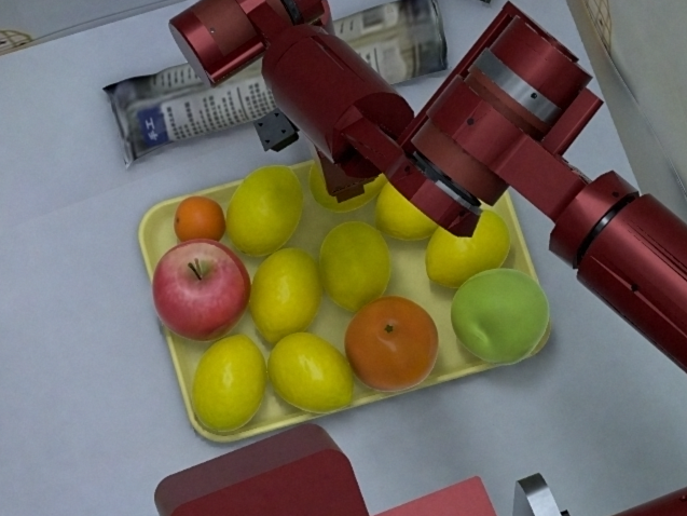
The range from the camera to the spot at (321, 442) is 1.7 m.
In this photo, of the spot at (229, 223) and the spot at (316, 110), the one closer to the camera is the spot at (316, 110).
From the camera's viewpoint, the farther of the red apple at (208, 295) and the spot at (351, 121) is the red apple at (208, 295).
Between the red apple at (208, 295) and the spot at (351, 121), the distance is 0.4 m.
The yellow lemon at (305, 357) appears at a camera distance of 2.5 m.
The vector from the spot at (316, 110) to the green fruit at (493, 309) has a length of 0.4 m.
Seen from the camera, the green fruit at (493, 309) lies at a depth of 2.5 m.
